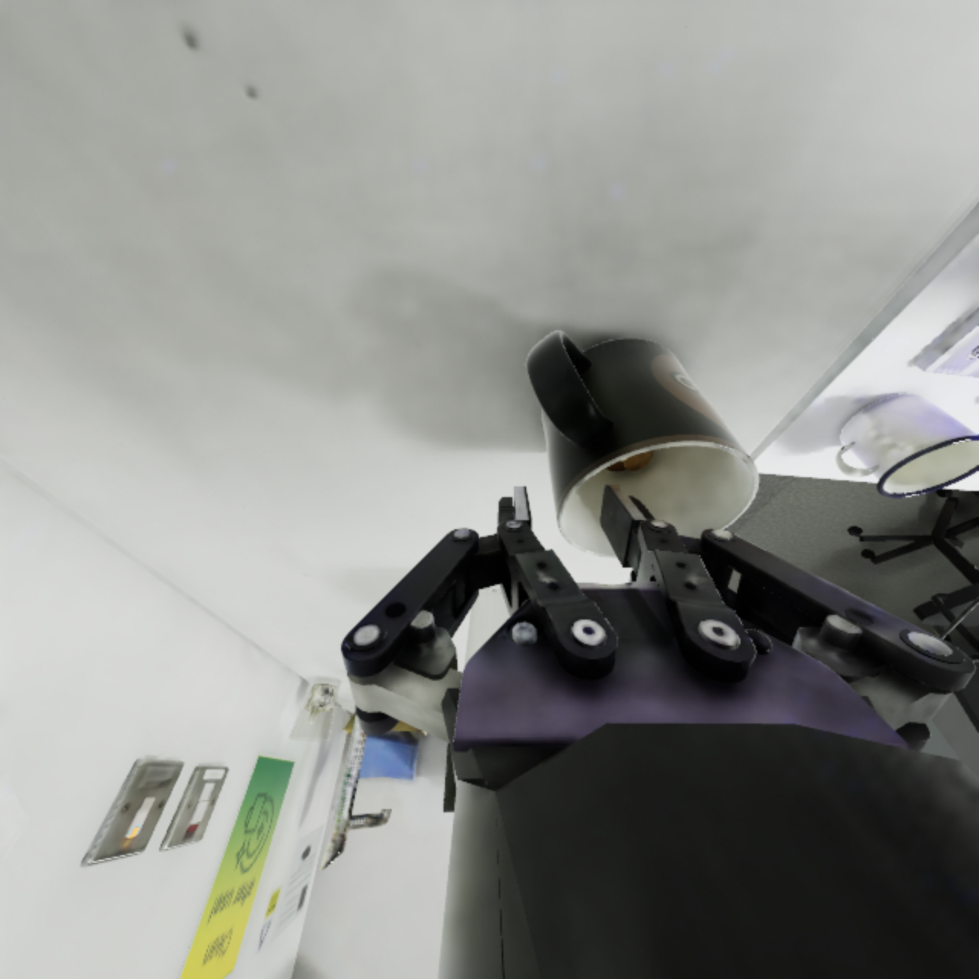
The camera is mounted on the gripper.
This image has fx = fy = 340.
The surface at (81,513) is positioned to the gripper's left.
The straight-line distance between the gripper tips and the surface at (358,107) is 17.7cm.
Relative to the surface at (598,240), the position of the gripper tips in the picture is lower.
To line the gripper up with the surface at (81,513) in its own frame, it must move 7.1cm down.
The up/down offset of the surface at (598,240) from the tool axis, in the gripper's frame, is 11.7cm up.
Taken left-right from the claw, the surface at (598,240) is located 1.2cm right.
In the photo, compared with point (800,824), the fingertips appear higher.
